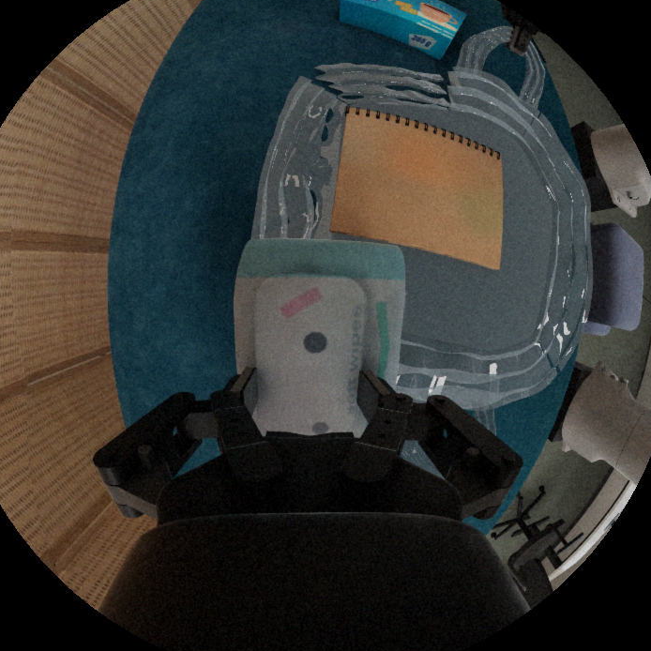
the spot at [154, 376] depth (from camera) (centimeters): 26
depth of the tan spiral notebook at [408, 163] (centimeters): 21
the spot at [154, 376] → the tan spiral notebook at [408, 163] length (centimeters): 38
depth of the spot at [390, 43] (centimeters): 18
